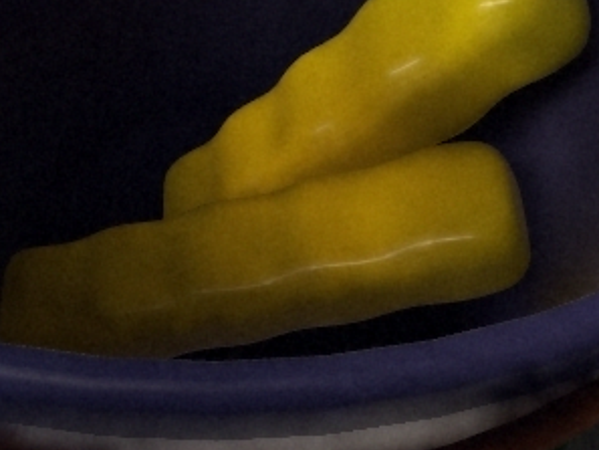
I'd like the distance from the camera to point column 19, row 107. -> I'd estimate 111 mm.
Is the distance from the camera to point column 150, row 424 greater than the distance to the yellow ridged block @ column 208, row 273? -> no
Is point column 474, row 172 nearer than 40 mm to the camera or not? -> no
